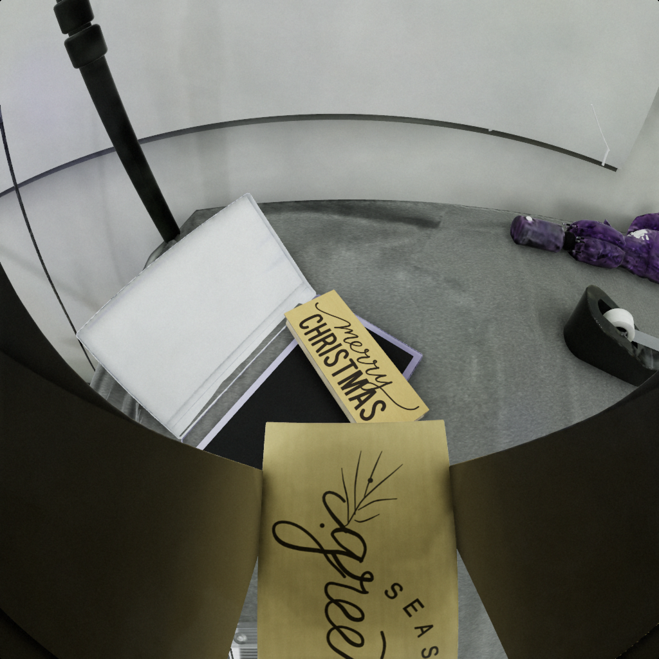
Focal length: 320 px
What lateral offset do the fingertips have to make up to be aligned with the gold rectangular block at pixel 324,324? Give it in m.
Something like 0.010 m left.
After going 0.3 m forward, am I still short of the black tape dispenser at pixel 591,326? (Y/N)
N
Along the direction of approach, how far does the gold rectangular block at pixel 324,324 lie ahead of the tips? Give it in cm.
Roughly 19.0 cm.
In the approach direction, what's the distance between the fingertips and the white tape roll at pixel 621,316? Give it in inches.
Still 6.3 in.
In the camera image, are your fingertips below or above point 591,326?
In the camera image, the fingertips are below point 591,326.
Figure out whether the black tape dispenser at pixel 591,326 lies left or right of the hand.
Right, no doubt.
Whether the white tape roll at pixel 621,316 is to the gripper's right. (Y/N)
Y
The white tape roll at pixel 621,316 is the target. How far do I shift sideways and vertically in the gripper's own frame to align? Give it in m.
Go 0.299 m right and 0.022 m up.
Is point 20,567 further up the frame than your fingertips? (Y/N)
N.
